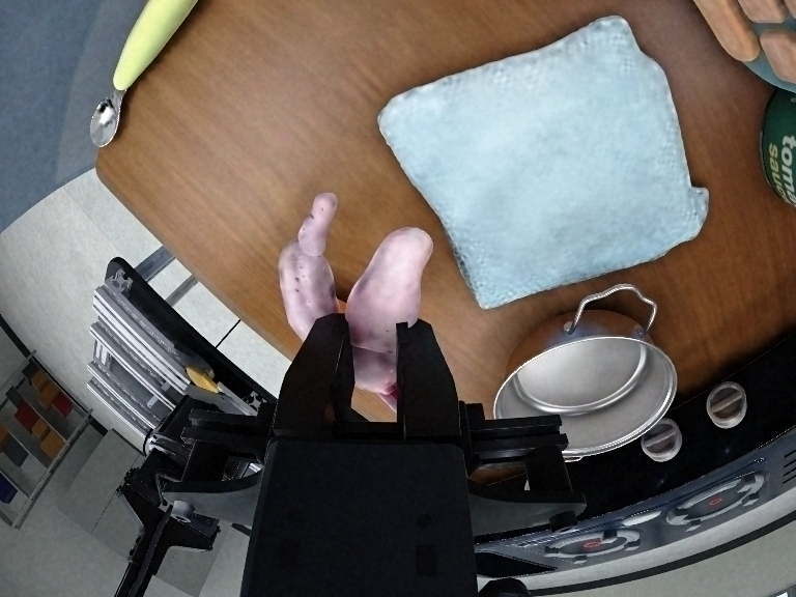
**Is 26 cm more than the distance from the fingertips to the spoon?
1. No
2. Yes**
2

**Left of the end effector or right of it, where's the light blue folded cloth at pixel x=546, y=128?
1. right
2. left**
1

**Give the horizontal offset in the image from the fingertips to the silver pot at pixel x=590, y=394.
1. right: 12.9 cm
2. left: 12.9 cm**
1

**Question for the scene: gripper goes 8.1 cm ahead in its facing direction — is the light blue folded cloth still beyond it?
1. Yes
2. No**
2

**remaining end effector advance to the silver pot?
1. 2.0 cm
2. 4.0 cm**
2

